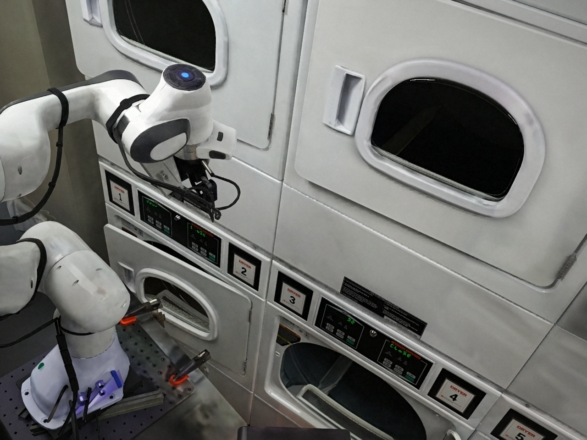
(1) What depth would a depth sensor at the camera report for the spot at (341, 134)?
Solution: Its depth is about 114.4 centimeters.
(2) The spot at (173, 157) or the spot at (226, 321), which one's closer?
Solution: The spot at (173, 157), by the look of it.
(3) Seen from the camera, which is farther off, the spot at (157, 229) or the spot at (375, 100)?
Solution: Farther: the spot at (157, 229)
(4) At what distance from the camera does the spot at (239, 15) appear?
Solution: The spot at (239, 15) sits about 114.3 centimeters away.
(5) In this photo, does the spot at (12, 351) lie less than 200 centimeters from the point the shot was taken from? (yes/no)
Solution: Yes.
